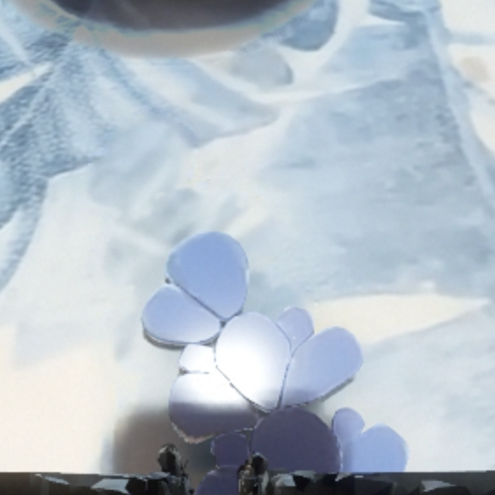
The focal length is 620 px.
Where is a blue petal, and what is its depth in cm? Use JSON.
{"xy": [176, 329], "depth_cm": 13.3}
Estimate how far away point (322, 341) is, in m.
0.132
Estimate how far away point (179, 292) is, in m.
0.137
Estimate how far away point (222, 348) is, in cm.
13.1
